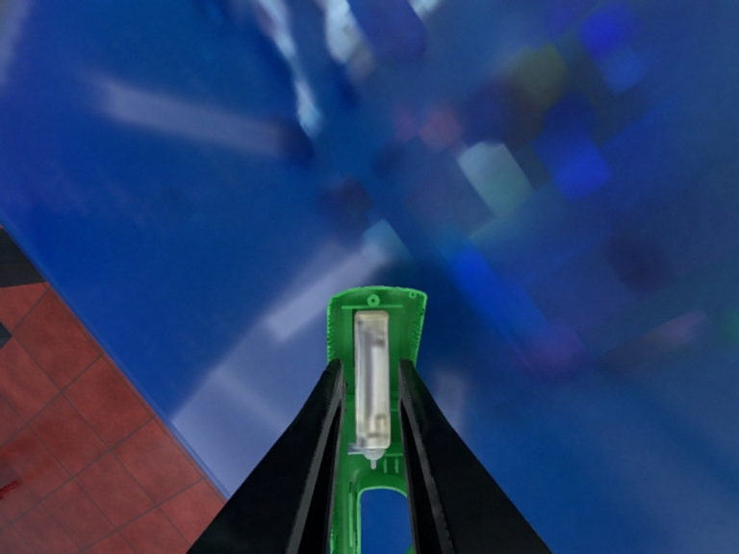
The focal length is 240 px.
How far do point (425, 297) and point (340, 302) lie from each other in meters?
0.037

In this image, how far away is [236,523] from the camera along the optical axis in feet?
0.136

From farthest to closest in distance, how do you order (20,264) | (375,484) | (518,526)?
(20,264)
(375,484)
(518,526)

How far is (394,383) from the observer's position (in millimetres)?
106

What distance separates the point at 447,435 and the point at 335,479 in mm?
46

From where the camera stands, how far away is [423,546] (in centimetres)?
6.7

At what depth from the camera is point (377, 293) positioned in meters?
0.106

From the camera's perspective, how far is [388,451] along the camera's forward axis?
100 mm

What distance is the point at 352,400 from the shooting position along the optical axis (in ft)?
0.333

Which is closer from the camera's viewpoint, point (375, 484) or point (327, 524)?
point (327, 524)

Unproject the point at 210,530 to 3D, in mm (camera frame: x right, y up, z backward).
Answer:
(-27, -44, -41)

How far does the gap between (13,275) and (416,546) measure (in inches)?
16.99

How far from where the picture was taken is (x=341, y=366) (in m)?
0.090

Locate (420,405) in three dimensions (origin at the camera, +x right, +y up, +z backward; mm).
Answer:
(15, -38, -69)

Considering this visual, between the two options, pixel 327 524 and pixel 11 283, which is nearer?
pixel 327 524

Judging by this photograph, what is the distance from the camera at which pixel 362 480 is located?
10.2cm

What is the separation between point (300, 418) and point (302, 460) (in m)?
0.013
